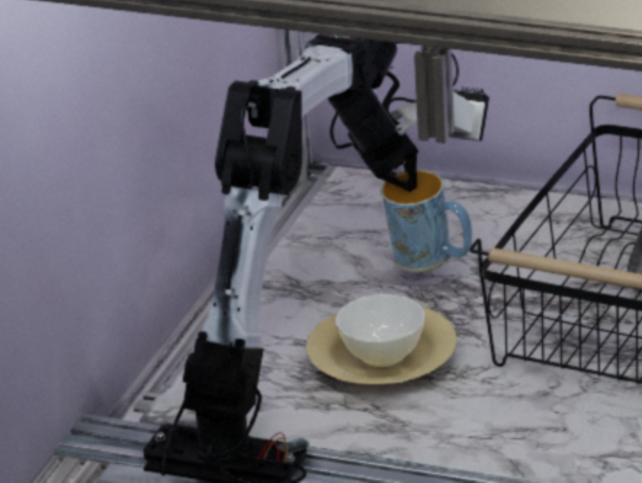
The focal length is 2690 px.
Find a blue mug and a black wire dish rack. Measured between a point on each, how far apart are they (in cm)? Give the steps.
Blue mug: pixel (417, 218), depth ≈ 363.2 cm
Black wire dish rack: pixel (584, 272), depth ≈ 336.2 cm
Offset across the image ≈ 22.3 cm
Depth offset = 363.2 − 336.2 = 27.0 cm
Total distance = √(offset across the image² + depth offset²) = √(22.3² + 27.0²) = 35.0 cm
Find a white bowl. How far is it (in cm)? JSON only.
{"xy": [376, 336], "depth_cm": 357.7}
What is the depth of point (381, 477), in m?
3.33
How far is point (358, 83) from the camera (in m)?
3.52
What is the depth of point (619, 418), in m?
3.42
